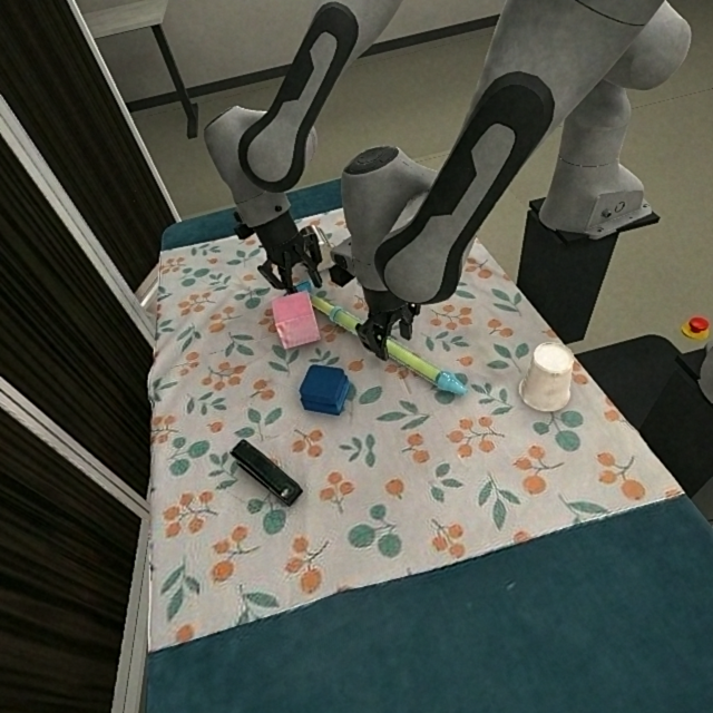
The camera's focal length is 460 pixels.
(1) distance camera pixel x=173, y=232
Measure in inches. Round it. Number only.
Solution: 48
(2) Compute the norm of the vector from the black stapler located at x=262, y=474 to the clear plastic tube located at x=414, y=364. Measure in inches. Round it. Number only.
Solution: 12
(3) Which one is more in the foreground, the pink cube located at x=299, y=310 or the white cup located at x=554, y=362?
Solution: white cup
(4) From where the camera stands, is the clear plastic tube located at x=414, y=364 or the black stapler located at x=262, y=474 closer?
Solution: black stapler
